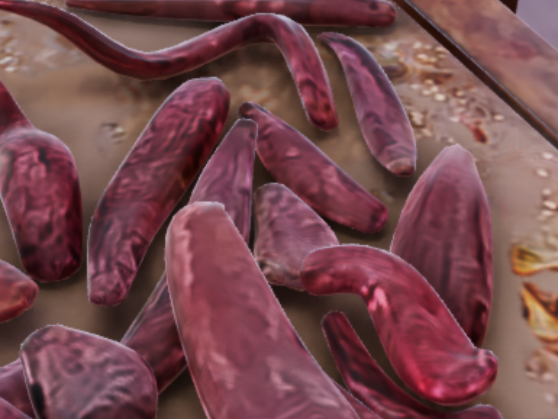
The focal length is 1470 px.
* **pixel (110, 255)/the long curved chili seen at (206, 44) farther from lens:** The long curved chili seen at (206, 44)
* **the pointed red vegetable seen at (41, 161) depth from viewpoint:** 49.5 centimeters
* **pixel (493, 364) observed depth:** 43.0 centimeters
